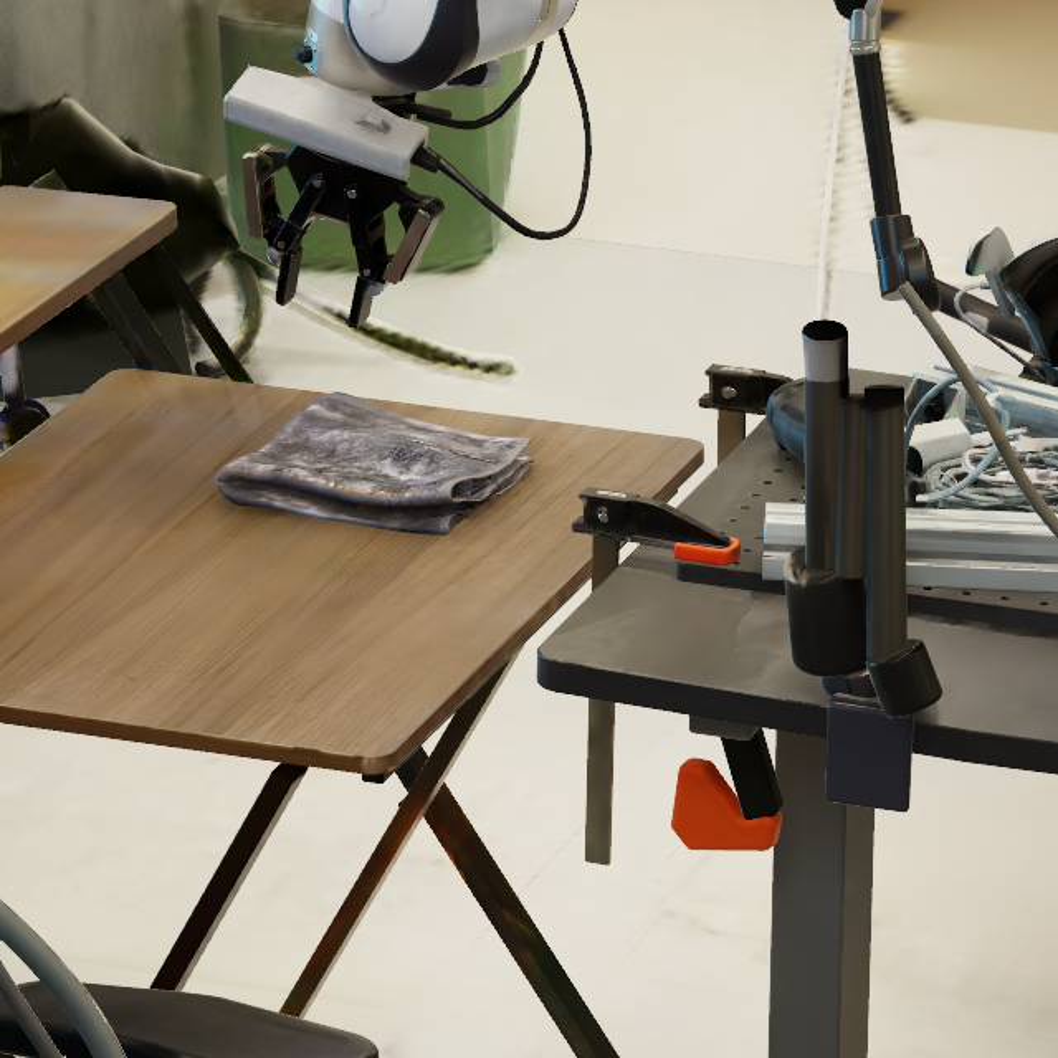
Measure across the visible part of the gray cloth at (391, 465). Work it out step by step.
Physical span ≈ 17.3 cm
Endpoints: (266, 444), (512, 487)
Span in pixels = √((512 - 266)² + (487 - 444)²) = 250 px
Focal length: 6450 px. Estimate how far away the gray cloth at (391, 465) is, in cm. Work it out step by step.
Distance from the camera = focal length × physical span / span in pixels = 6450 × 17.3 / 250 = 446.3 cm
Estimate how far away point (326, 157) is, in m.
4.32
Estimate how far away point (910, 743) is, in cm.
385.5
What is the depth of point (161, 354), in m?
4.65
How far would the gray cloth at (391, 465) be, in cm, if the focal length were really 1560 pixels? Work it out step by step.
Distance from the camera = focal length × physical span / span in pixels = 1560 × 17.3 / 250 = 108.0 cm
